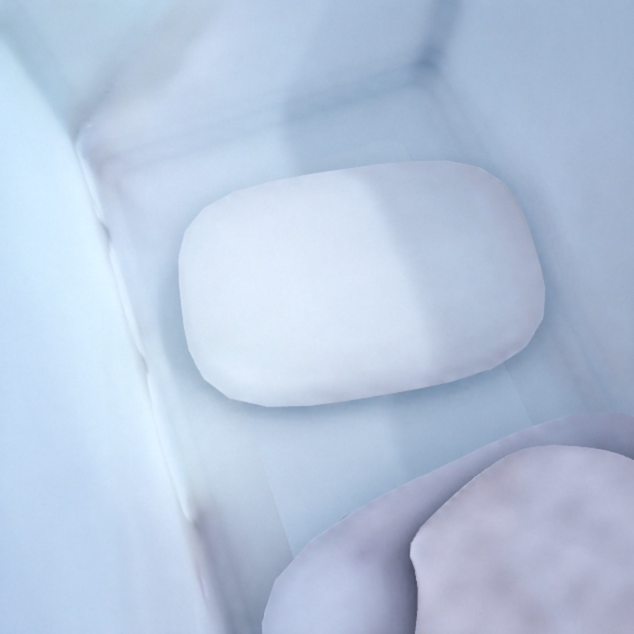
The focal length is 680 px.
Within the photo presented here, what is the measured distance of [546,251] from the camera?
0.392 metres

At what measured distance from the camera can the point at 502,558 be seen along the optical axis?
0.226 m

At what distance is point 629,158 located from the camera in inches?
12.03

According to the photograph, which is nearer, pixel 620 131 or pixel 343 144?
pixel 620 131

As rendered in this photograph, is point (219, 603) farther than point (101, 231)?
No

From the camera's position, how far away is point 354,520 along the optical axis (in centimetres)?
26.8

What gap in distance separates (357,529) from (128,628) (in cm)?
9.3

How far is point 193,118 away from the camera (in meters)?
0.420

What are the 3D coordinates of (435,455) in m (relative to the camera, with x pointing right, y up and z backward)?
(0.065, -0.076, -0.374)

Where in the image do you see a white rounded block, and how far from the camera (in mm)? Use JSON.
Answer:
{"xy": [269, 313], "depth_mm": 340}

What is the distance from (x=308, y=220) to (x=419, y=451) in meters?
0.140

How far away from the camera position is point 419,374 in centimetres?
34.3

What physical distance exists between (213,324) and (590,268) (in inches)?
7.89

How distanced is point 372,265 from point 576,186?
11.3 cm

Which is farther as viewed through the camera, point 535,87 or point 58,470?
point 535,87

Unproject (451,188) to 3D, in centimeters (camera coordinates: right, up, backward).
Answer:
(7.2, 6.9, -36.6)

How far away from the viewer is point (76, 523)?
19.5 cm

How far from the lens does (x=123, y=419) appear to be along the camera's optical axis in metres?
0.282
